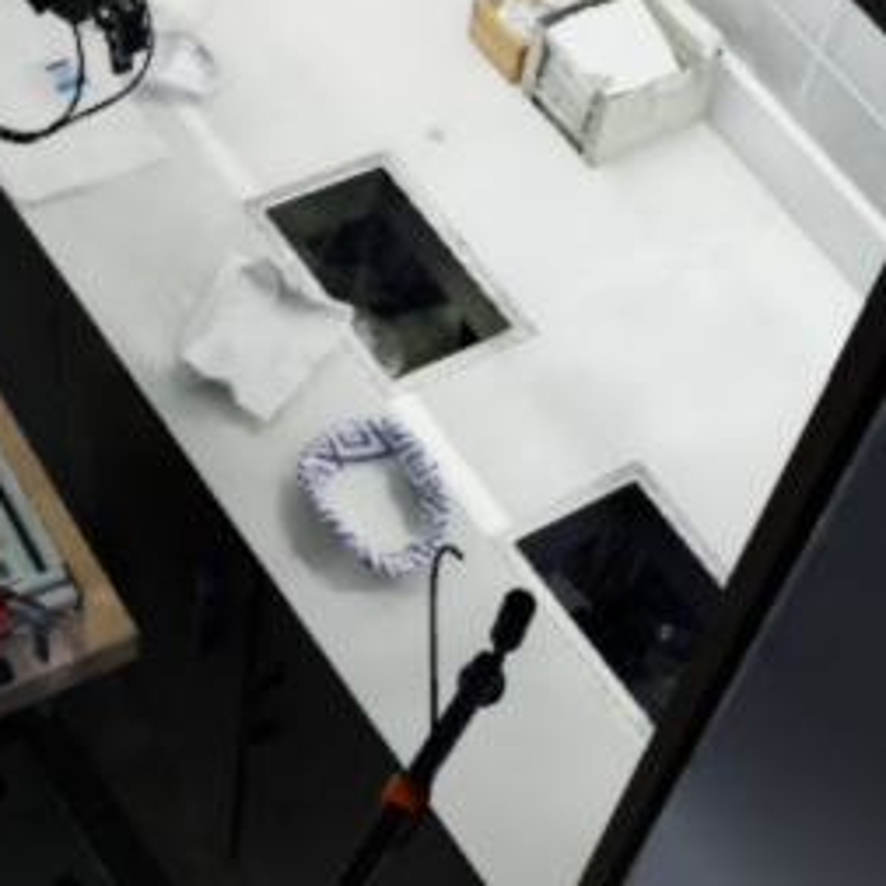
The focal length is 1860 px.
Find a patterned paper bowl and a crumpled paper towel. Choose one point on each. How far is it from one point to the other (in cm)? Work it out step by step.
Patterned paper bowl: at (383, 481), depth ≈ 179.7 cm
Crumpled paper towel: at (274, 348), depth ≈ 184.1 cm
Difference in the image plane ≈ 17.4 cm
Depth difference = 184.1 − 179.7 = 4.4 cm
Straight-line distance = √(difference in the image plane² + depth difference²) = √(17.4² + 4.4²) = 17.9 cm
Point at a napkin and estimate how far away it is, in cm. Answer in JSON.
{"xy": [586, 33], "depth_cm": 205.5}
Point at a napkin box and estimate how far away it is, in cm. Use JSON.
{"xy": [653, 124], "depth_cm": 209.6}
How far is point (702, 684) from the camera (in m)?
1.133
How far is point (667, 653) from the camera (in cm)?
219.8
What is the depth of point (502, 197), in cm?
203.8
